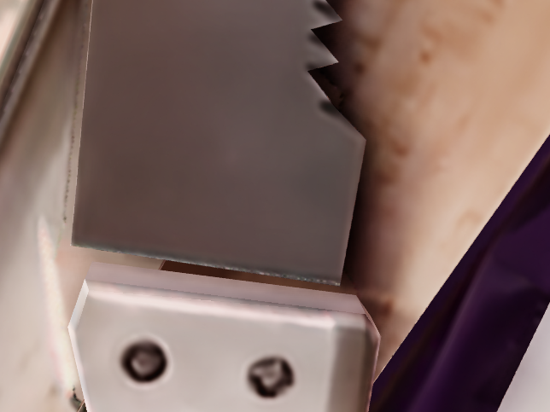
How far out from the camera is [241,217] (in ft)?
0.575

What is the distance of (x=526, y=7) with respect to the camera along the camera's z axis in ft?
0.582

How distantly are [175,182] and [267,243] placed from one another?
2.4cm

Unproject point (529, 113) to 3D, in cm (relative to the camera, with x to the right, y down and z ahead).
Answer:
(5.4, -2.0, 18.1)

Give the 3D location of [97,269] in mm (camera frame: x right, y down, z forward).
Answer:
(-38, 13, 174)

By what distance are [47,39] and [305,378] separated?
0.297ft

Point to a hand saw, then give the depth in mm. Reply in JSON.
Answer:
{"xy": [206, 70], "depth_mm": 167}

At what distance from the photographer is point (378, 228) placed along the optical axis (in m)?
0.186

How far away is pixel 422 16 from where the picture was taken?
0.178 metres

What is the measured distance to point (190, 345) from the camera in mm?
171

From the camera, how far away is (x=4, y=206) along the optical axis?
18.0cm

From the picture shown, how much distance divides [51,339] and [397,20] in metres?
0.104

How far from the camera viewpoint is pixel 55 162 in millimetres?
178

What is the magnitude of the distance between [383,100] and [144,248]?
0.061m

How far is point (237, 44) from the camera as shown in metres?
0.167
